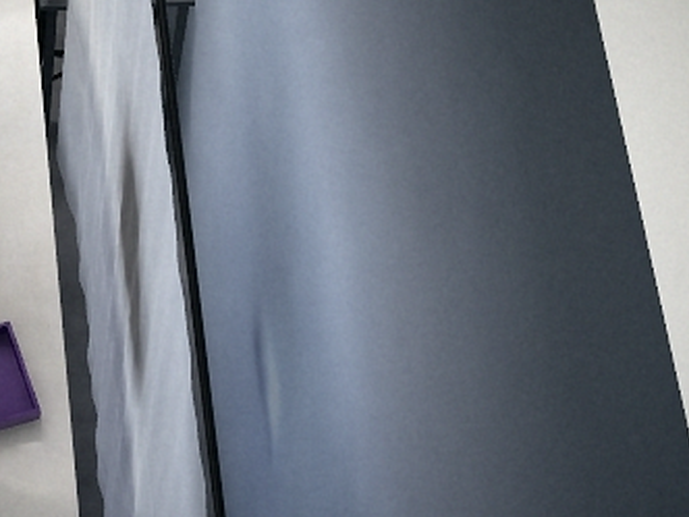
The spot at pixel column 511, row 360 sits 270 centimetres from the camera.
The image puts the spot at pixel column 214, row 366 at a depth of 521 centimetres.
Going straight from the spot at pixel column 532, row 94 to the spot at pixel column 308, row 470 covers 164 centimetres.
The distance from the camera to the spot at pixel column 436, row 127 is 300 centimetres.
